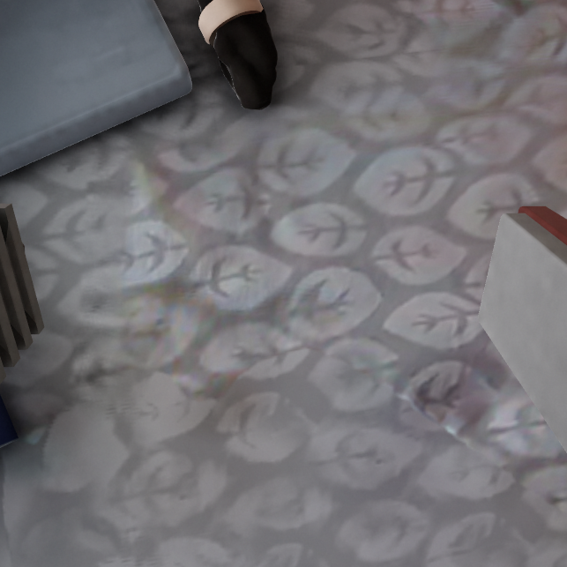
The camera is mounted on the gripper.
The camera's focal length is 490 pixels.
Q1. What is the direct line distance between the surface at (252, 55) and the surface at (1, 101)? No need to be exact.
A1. 7 centimeters

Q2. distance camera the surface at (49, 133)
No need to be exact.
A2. 14 centimeters

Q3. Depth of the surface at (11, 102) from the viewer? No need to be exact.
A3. 13 centimeters

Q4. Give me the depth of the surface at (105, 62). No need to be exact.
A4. 14 centimeters

